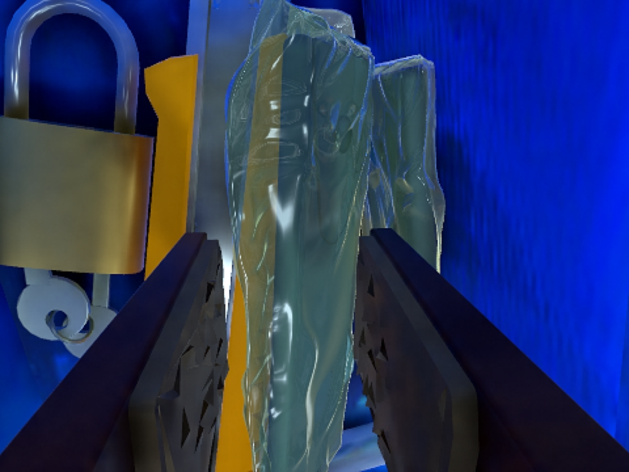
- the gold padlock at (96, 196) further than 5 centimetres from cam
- yes
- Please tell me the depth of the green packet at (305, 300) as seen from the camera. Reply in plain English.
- 8.4 centimetres or so.
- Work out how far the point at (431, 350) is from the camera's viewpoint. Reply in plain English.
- Somewhere near 3.9 centimetres.
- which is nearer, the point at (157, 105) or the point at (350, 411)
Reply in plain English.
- Closer: the point at (157, 105)
